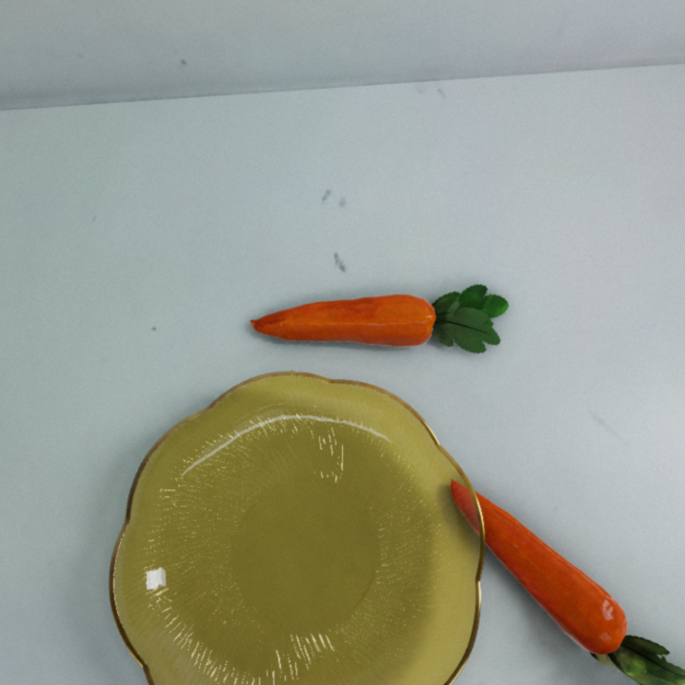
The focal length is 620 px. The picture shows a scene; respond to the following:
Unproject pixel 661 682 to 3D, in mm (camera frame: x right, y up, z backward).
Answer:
(200, -214, -383)

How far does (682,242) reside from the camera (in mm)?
522

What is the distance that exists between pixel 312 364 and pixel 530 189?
0.811 ft

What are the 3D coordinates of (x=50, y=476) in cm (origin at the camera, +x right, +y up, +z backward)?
(-21.9, -10.1, -46.5)

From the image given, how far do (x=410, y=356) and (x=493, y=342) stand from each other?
0.215 feet

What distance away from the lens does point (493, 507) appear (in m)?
0.43

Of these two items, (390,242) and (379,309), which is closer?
(379,309)

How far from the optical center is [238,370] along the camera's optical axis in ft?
1.61

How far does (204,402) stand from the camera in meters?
0.48

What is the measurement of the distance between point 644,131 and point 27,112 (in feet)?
1.86

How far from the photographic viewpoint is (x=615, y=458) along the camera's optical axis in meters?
0.46

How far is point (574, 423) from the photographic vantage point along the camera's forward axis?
471 millimetres

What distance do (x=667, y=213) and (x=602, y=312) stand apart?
0.376ft

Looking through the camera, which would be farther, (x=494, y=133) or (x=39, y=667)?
(x=494, y=133)

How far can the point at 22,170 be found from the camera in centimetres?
56.0

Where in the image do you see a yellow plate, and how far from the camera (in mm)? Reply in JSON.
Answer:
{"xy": [235, 548], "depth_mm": 440}

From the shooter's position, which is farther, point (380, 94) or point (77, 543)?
point (380, 94)

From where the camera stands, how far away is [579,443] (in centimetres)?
46.5
